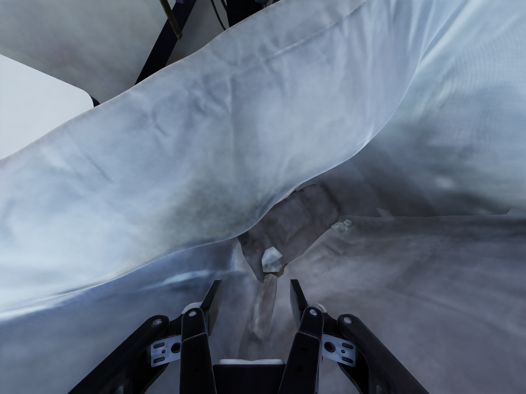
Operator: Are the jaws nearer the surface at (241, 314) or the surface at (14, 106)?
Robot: My pick is the surface at (241, 314).
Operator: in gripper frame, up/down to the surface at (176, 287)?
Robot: Jog 0.9 cm down.
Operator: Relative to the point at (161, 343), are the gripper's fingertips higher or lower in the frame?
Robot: In the frame, the gripper's fingertips appear higher than the point at (161, 343).
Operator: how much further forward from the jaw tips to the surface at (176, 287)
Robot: 1.2 cm or so.
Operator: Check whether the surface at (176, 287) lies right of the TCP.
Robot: Nope
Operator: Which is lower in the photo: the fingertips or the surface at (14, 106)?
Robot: The fingertips are lower in the photo.
